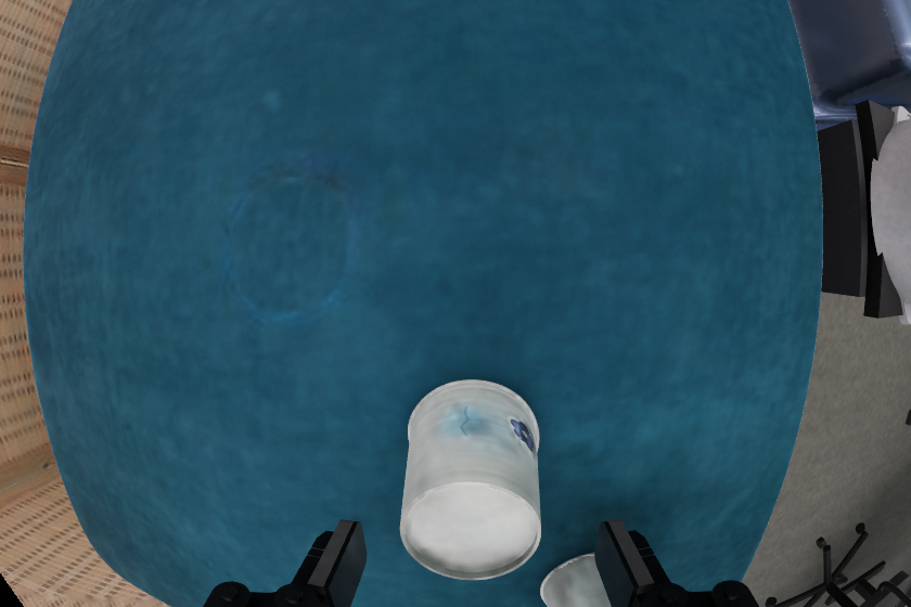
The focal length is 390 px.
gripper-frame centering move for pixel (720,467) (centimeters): 16 right, then 4 down
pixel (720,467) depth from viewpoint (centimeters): 20
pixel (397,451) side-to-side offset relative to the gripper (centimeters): 5 left
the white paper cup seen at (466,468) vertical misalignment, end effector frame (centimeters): 3 up
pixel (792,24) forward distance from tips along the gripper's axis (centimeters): 8
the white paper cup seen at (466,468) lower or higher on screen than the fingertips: higher
